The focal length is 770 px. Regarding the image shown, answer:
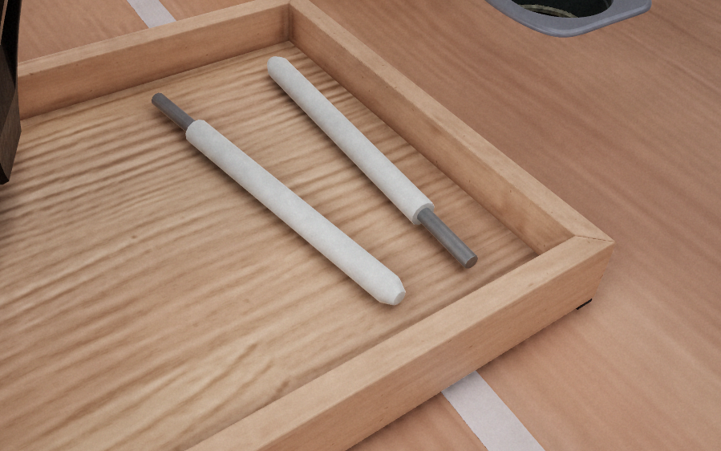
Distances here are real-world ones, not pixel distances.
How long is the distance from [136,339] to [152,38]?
4.49 inches

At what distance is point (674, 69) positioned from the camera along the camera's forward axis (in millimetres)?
311

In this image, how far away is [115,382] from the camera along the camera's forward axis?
179 mm

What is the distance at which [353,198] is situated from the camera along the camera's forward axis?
22.9cm

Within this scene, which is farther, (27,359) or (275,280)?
(275,280)

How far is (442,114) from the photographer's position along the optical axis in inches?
9.29

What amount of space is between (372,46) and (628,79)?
103 millimetres

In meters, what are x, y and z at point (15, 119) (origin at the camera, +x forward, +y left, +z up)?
(0.185, 0.082, 0.025)

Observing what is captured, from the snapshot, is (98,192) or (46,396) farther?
(98,192)

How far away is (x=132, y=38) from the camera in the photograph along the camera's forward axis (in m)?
0.26

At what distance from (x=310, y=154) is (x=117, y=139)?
0.06m

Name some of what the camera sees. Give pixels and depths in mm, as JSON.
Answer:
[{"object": "rod", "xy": [298, 211], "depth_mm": 212}]

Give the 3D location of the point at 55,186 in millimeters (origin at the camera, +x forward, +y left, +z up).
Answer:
(225, 89, 11)

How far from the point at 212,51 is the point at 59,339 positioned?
0.13 m

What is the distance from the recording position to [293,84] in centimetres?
25.7

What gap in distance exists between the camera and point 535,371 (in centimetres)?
20.0

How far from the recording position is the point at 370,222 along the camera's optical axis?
222 mm

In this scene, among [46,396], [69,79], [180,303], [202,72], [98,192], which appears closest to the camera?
[46,396]
